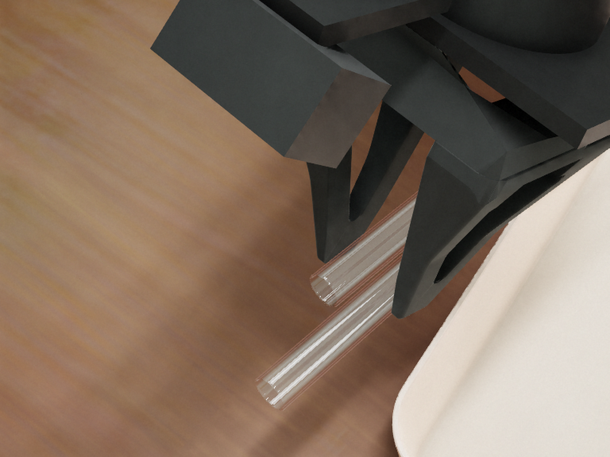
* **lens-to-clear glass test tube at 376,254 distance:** 439 mm
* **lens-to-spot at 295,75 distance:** 306 mm
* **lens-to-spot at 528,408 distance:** 502 mm
